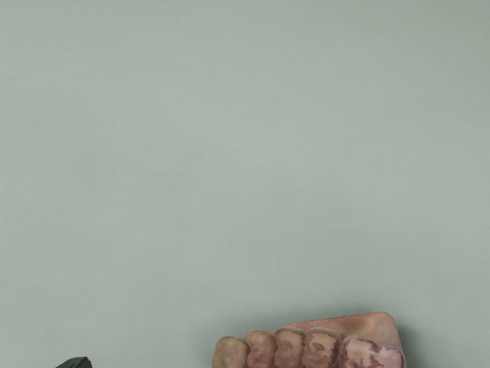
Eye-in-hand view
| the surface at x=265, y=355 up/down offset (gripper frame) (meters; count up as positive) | -0.021 |
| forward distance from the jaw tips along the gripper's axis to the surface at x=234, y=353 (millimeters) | 34 |
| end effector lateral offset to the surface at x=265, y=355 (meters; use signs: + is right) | -0.013 |
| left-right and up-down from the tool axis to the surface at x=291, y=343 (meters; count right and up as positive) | -0.007, -0.019 |
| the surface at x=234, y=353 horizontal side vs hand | left |
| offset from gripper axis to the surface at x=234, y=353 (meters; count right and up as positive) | -0.021, -0.021 |
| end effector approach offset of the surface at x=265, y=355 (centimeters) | 3.3 |
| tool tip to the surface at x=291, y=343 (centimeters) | 4.0 |
